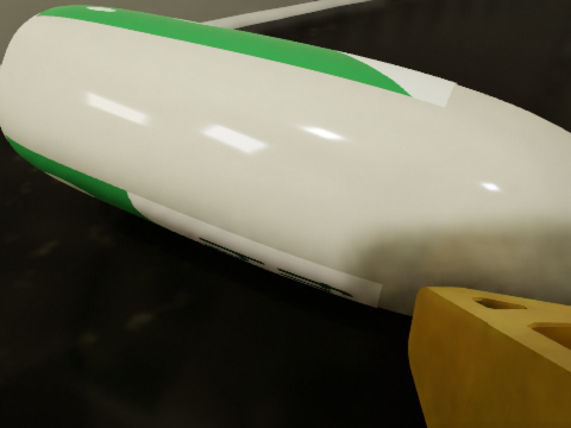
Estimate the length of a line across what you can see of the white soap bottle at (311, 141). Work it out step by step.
True span ≈ 4.1 cm
Endpoints: (274, 272), (338, 51)
Span in the image = √((338 − 274)² + (272 − 51)²) = 230 px
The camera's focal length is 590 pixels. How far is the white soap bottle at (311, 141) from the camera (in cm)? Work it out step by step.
Distance = focal length × true span ÷ span in the image = 590 × 4.1 ÷ 230 = 10.5 cm
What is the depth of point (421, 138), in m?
0.091
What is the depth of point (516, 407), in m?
0.064
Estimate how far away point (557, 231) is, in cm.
8.9
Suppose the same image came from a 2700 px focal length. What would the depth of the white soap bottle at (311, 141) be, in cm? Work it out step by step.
Distance = focal length × true span ÷ span in the image = 2700 × 4.1 ÷ 230 = 48.1 cm
